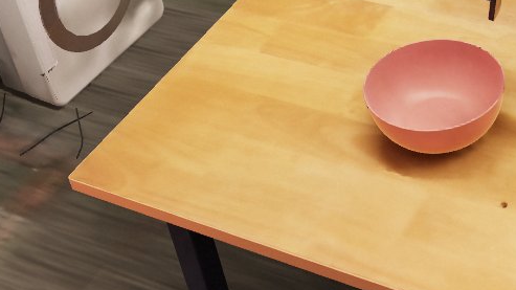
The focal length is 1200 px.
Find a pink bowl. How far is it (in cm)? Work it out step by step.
Pixel: (413, 87)
Opposite edges: (363, 96), (503, 96)
Span in pixels = 503 − 363 = 140 px
Real span ≈ 16.8 cm
Depth = focal length × real span / span in pixels = 1200 × 16.8 / 140 = 144.0 cm
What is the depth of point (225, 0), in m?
3.091
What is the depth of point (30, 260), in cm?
245.8
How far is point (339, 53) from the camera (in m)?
1.626
